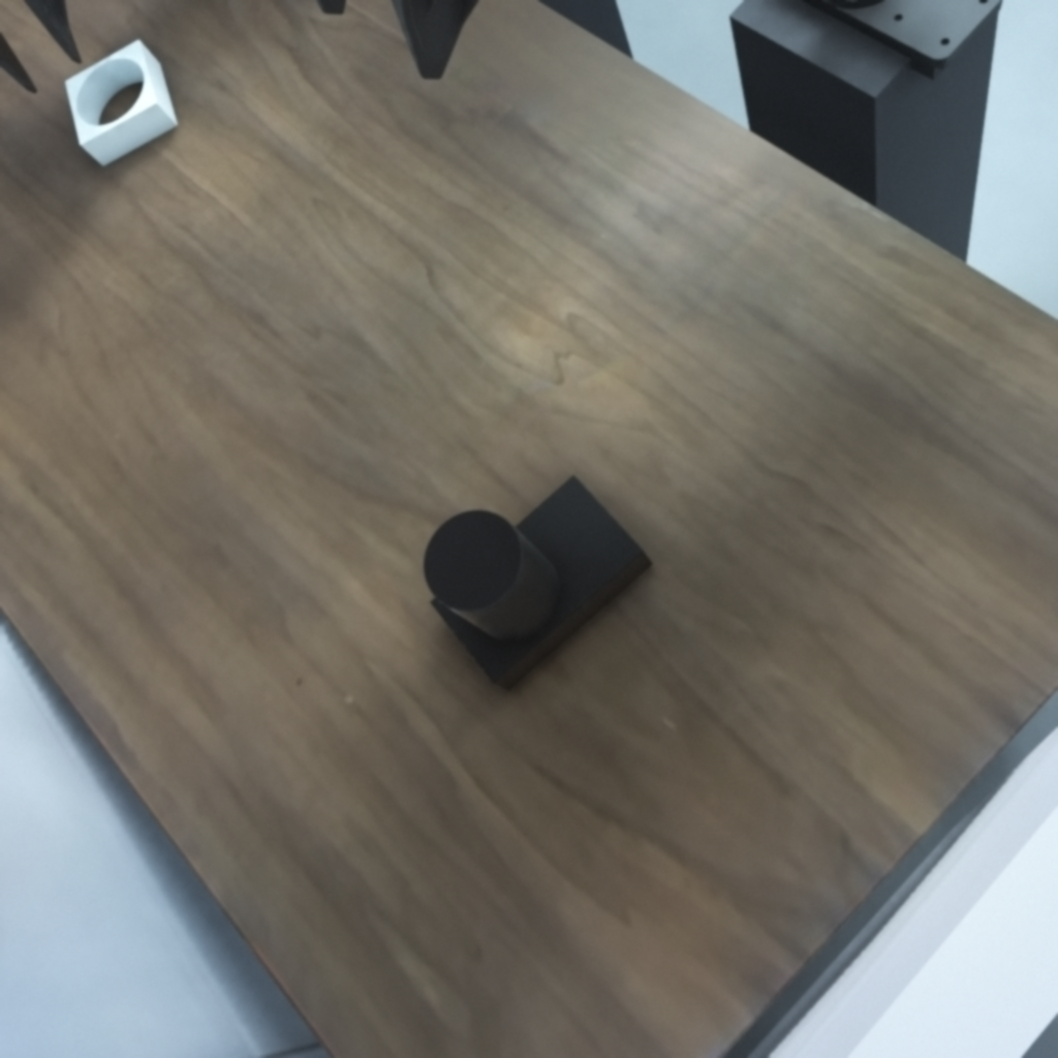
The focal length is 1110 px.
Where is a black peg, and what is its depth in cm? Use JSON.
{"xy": [504, 591], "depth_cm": 57.6}
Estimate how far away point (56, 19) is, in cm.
83.3
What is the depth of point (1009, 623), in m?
0.596
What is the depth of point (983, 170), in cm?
147.3
